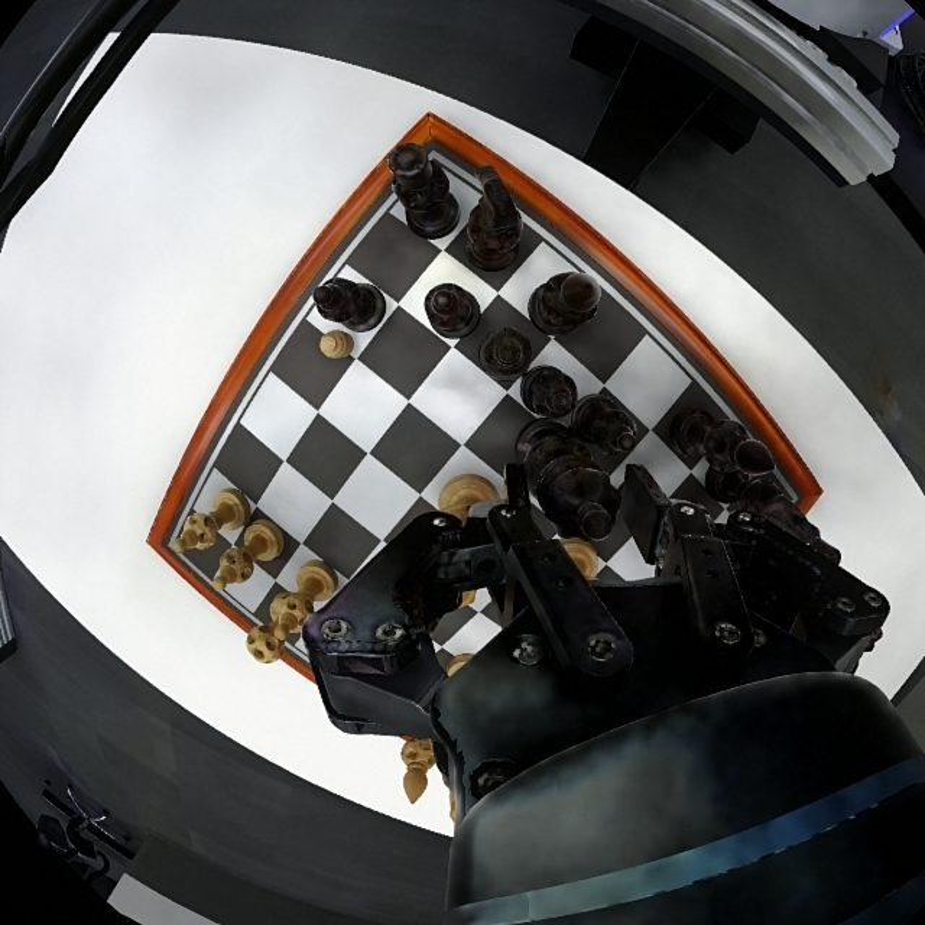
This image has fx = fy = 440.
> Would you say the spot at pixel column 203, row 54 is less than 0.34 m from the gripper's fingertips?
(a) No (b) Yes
(a) No
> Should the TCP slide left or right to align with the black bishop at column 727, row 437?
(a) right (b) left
(a) right
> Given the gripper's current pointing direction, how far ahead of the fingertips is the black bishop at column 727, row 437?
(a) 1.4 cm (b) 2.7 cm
(b) 2.7 cm
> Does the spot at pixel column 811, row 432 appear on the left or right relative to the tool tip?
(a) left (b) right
(b) right
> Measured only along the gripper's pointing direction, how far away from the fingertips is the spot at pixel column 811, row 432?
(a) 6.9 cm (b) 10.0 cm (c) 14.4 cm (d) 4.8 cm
(b) 10.0 cm
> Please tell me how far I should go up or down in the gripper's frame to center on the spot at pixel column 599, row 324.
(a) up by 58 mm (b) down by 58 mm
(a) up by 58 mm
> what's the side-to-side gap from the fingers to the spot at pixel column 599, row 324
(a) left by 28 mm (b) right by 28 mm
(b) right by 28 mm
